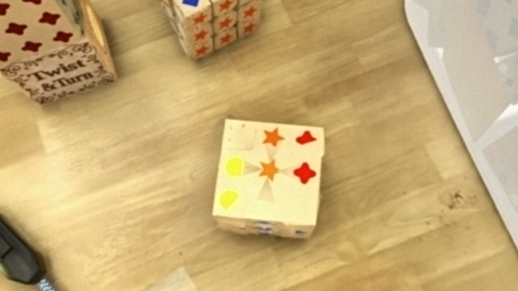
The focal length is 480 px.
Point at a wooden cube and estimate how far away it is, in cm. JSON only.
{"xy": [261, 194], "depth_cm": 25.6}
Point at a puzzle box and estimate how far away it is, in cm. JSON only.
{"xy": [58, 69], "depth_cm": 30.3}
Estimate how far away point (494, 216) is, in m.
0.30
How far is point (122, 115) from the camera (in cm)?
33.3
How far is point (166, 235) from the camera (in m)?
0.31
